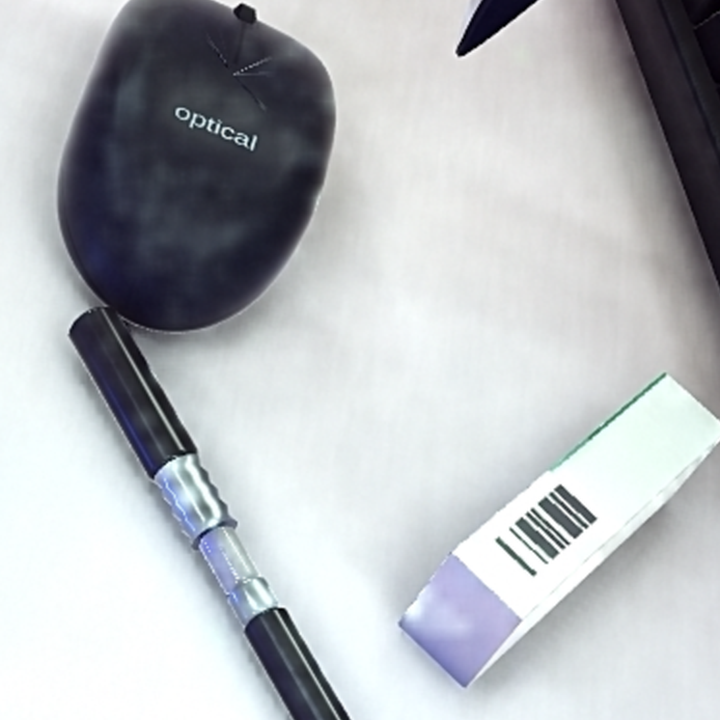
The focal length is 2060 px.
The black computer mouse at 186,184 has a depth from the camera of 0.449 m.
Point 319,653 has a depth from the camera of 0.422 m.
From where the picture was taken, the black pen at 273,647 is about 0.407 m away.
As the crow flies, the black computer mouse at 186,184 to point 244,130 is 0.021 m.
